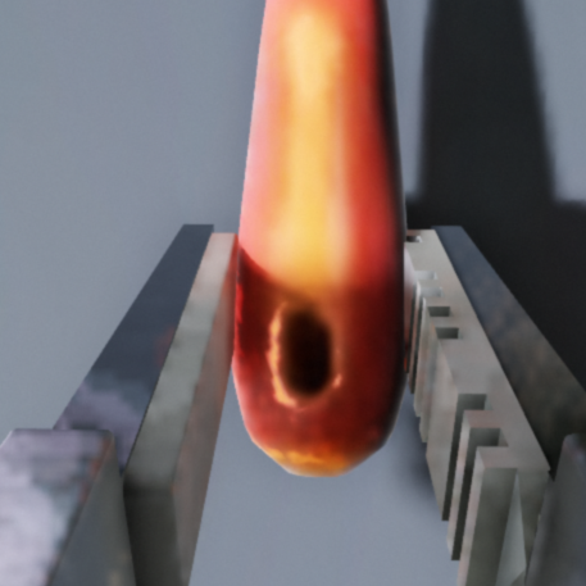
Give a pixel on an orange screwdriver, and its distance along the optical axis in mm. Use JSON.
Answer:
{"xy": [294, 304], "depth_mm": 70}

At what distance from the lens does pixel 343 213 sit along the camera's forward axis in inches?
2.78

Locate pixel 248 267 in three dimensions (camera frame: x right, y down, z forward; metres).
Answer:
(-0.005, -0.003, 0.074)

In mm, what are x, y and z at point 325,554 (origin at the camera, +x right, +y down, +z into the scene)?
(6, 48, 123)

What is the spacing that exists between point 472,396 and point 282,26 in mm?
48

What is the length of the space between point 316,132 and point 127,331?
0.098ft

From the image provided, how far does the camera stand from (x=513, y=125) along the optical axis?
11.2 cm

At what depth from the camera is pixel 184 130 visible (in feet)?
0.40

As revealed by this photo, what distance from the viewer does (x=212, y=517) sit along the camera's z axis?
0.13 metres

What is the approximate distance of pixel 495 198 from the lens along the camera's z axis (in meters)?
0.11

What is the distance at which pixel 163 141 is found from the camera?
0.403 feet

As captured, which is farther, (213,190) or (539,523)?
(213,190)

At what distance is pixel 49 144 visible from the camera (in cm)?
12.7

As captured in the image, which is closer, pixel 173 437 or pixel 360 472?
pixel 173 437

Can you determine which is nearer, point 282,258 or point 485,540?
point 485,540

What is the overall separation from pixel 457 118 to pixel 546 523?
0.280ft

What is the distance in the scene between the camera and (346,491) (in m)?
0.12
